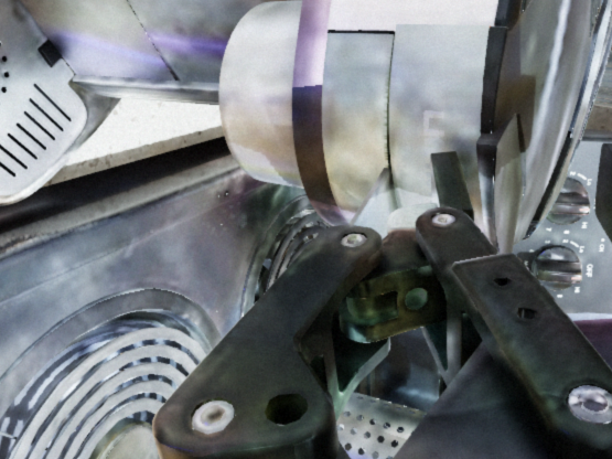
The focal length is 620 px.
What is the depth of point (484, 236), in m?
0.119
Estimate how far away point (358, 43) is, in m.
0.175
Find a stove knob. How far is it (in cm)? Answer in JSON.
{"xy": [566, 270], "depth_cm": 63.6}
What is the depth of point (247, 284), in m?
0.522
